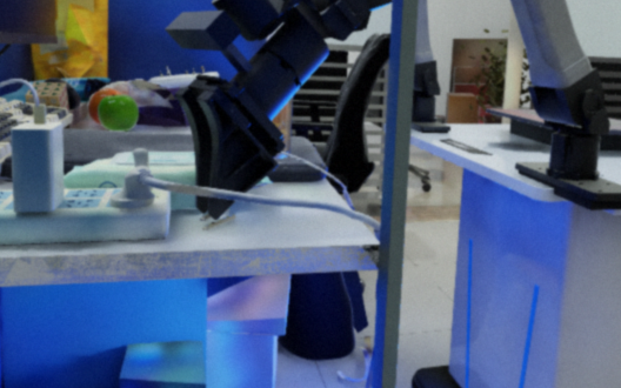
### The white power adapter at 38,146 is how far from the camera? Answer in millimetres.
about 518mm

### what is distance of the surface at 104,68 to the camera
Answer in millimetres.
about 1489mm

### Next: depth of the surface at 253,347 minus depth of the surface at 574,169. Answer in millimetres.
about 751mm

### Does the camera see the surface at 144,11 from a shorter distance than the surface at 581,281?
no

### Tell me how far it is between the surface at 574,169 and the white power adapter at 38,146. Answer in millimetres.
about 632mm

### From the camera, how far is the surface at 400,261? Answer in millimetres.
about 539mm

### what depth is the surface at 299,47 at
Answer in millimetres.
about 586mm

